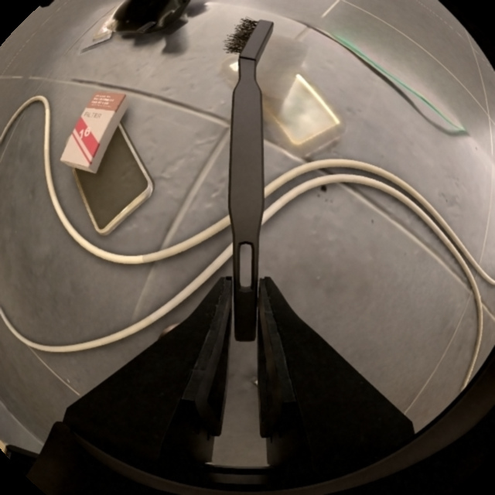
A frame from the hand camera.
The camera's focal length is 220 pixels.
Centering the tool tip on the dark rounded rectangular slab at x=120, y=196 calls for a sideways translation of 14.7 centimeters left.
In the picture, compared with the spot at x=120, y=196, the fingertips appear lower.
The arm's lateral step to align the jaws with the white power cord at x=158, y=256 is 9.2 centimeters left.
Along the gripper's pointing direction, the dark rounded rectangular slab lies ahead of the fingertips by 13.8 centimeters.
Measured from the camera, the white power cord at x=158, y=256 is 21.1 centimeters away.
